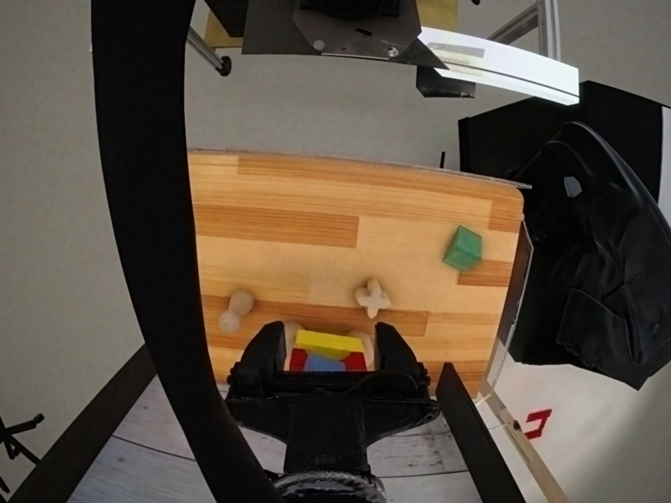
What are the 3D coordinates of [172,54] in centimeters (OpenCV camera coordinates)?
(-1.4, -1.6, 2.3)

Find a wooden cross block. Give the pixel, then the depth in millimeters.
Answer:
(364, 297), 306 millimeters

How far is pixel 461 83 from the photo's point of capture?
0.995ft

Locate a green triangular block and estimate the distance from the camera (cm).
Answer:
[457, 253], 30.9 cm

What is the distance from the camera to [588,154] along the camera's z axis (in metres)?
0.334

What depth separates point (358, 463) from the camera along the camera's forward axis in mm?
101

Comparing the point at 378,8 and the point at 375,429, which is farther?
the point at 378,8

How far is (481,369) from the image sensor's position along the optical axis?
360 mm

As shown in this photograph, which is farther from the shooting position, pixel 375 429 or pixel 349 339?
pixel 349 339

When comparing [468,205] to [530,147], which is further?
[530,147]

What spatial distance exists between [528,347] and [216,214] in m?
0.542

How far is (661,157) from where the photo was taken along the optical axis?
35.6 centimetres

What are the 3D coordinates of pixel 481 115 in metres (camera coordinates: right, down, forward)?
(0.328, -0.304, 0.669)

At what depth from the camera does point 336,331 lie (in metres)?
0.340

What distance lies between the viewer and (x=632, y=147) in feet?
1.160

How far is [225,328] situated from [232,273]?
68 millimetres

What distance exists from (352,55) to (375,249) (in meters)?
0.179

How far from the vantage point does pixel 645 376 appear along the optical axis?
404mm

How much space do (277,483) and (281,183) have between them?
0.842 ft
